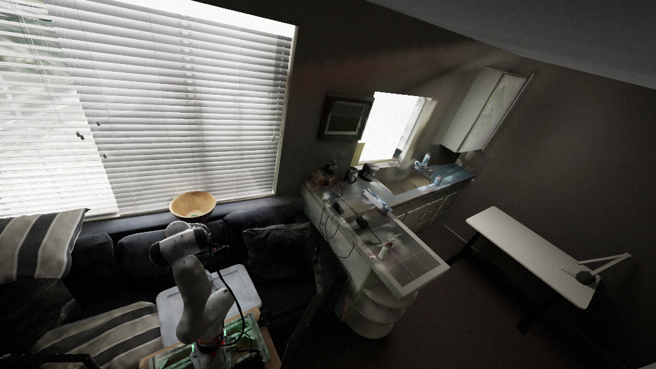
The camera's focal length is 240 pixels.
In camera coordinates, the spot at (x=234, y=254) has a depth of 2.03 metres.
From where the picture was taken, the zebra patterned wooden bowl located at (x=188, y=205) is about 1.90 metres away.
The dark gray pillow located at (x=271, y=243) and the zebra patterned wooden bowl located at (x=188, y=205) sit about 0.72 metres from each other.
The estimated depth of the striped pillow located at (x=31, y=247) from the camera is 1.21 metres.
